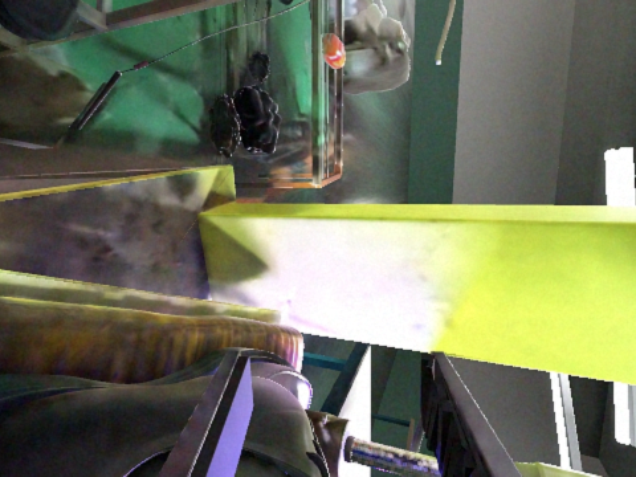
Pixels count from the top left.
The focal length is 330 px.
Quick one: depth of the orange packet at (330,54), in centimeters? Somewhere near 135 centimeters.
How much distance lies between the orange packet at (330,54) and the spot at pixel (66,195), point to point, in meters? Around 1.29 meters, point to point.
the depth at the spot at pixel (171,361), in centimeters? Close to 23 centimeters.
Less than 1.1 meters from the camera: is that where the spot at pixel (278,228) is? Yes.
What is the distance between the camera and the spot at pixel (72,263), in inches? I'd estimate 13 inches.
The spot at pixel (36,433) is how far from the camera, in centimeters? Around 10 centimeters.
